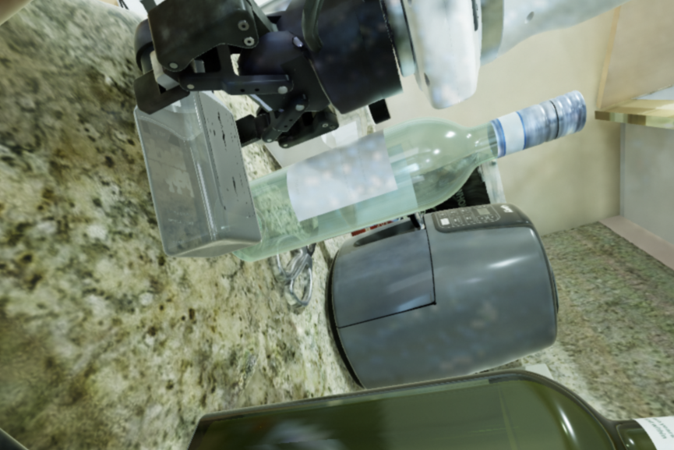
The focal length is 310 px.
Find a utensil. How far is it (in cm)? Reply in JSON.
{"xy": [292, 271], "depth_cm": 37.8}
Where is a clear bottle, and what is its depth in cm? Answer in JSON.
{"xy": [308, 213], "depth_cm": 26.1}
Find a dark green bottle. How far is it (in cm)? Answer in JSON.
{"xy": [548, 448], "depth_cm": 13.1}
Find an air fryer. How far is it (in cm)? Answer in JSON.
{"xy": [478, 334], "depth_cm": 43.3}
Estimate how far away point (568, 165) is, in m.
0.771
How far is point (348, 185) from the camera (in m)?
0.247
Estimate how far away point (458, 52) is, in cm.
13.6
